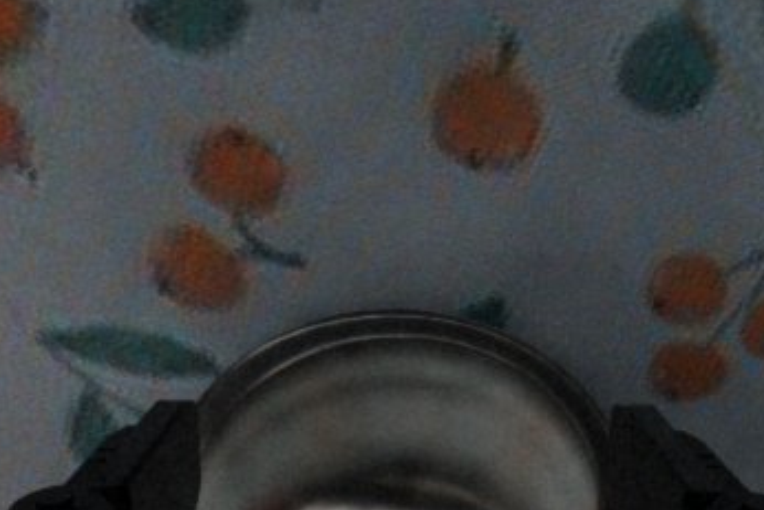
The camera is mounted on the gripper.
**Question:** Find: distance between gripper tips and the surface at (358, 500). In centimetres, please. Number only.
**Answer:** 2.6

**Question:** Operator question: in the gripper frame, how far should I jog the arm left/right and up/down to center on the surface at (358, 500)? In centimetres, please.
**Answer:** left 1.0, down 2.0

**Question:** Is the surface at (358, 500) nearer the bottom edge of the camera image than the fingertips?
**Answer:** yes

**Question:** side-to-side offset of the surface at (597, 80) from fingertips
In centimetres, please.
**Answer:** right 4.5

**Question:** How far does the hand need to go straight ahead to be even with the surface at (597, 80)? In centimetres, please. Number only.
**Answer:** 3.7

